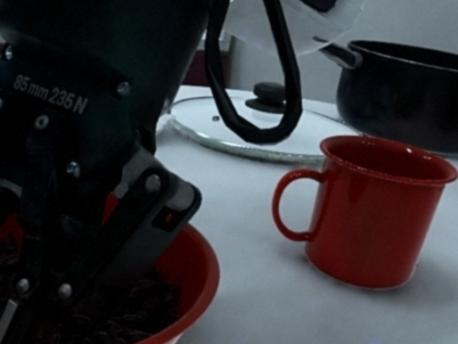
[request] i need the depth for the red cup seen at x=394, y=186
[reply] It's about 33.6 centimeters away.
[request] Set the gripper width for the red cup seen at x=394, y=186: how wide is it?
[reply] Close to 10.0 centimeters.
